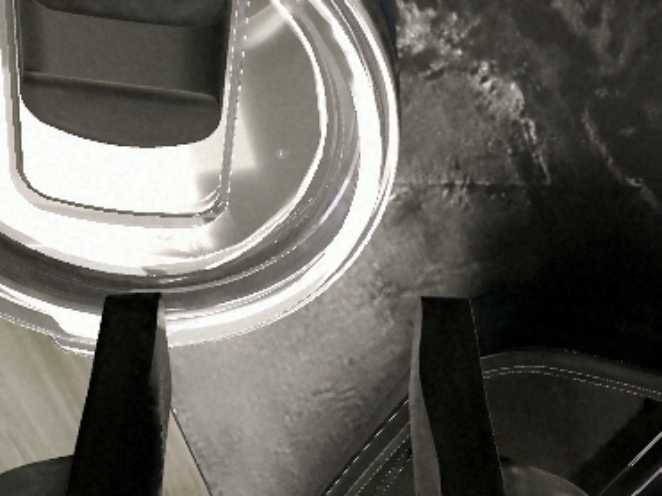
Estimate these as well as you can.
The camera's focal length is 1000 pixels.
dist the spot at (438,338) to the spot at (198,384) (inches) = 9.1
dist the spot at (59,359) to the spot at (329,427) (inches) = 52.6
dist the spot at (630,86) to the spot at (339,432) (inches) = 6.5
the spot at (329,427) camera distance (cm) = 36.0
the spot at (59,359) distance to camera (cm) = 161.7
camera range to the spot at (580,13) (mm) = 253
